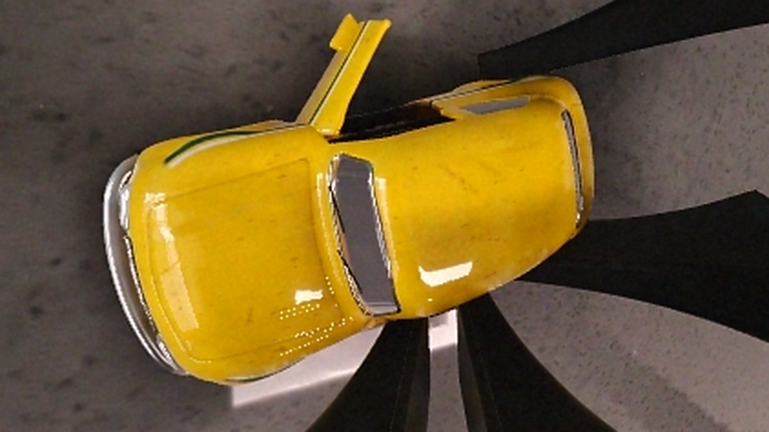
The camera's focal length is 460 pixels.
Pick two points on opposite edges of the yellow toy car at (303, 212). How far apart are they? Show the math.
Physical size ≈ 9.7 cm
Opposite edges: (122, 306), (564, 78)
Apparent size = √((564 − 122)² + (306 − 78)²) = 497 px
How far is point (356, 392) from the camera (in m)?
0.072
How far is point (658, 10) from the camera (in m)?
0.090
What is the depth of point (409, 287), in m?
0.075
